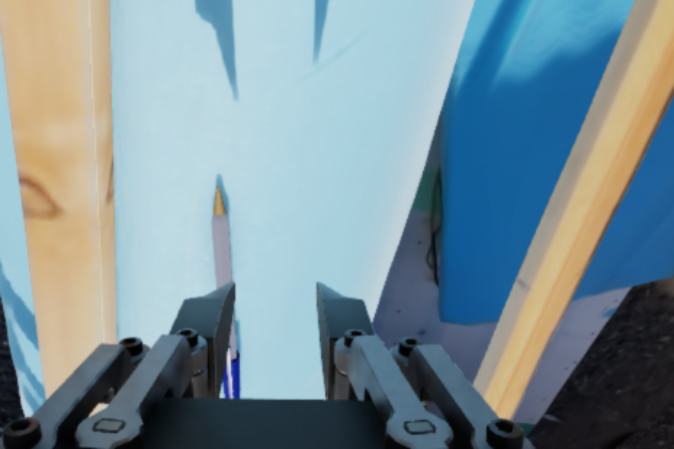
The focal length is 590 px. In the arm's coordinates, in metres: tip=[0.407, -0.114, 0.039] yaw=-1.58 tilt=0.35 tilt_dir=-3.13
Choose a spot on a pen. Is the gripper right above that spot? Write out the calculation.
Pen: at (220, 249)
Spot straight below the gripper: (276, 198)
Offset right in the image: about -0.024 m
Offset up in the image: about -0.015 m
Image right, in the arm's axes = (cos(yaw), sin(yaw)) = (cos(-1.58), sin(-1.58)) = (-0.009, -1.000)
Image up, in the arm's axes = (-sin(yaw), cos(yaw)) = (1.000, -0.009)
Move = offset right * image right + offset up * image up = -0.024 * (-0.009, -1.000) + (-0.015) * (1.000, -0.009) = (-0.015, 0.024) m
Goal = tip + move = (0.407, -0.114) + (-0.015, 0.024) = (0.392, -0.090) m
Length of the move = sqrt((-0.015)^2 + 0.024^2) = 0.028 m
Lined up (within 0.02 m)? 0.028 >= 0.02, so no
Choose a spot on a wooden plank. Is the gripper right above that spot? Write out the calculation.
Wooden plank: at (628, 102)
Spot straight below the gripper: (276, 198)
Offset right in the image: about 0.212 m
Offset up in the image: about -0.001 m
Image right, in the arm's axes = (cos(yaw), sin(yaw)) = (cos(-1.58), sin(-1.58)) = (-0.009, -1.000)
Image up, in the arm's axes = (-sin(yaw), cos(yaw)) = (1.000, -0.009)
Move = offset right * image right + offset up * image up = 0.212 * (-0.009, -1.000) + (-0.001) * (1.000, -0.009) = (-0.003, -0.212) m
Goal = tip + move = (0.407, -0.114) + (-0.003, -0.212) = (0.404, -0.326) m
Length of the move = sqrt((-0.003)^2 + (-0.212)^2) = 0.212 m
Lined up (within 0.02 m)? 0.212 >= 0.02, so no
